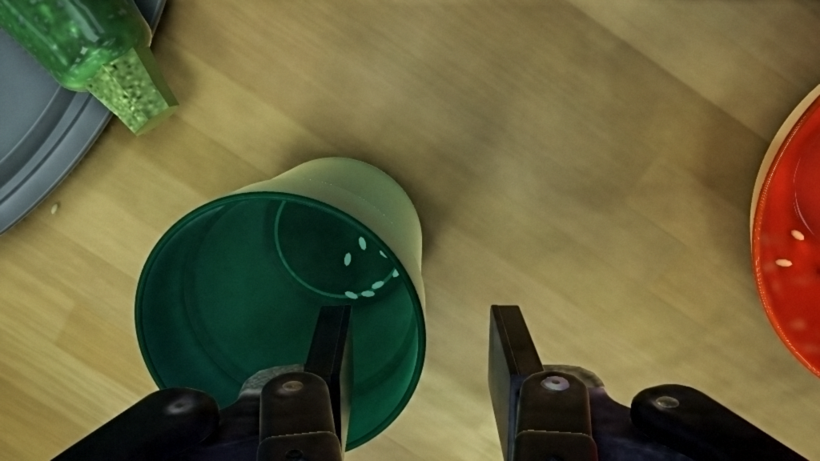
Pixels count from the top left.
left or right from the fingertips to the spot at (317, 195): left
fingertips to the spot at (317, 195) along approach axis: 0.012 metres
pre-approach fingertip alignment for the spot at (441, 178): 0.008 metres right, 0.019 metres up
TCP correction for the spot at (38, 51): 0.110 metres left, 0.064 metres up
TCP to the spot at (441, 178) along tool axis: 0.086 metres
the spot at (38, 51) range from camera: 0.214 metres
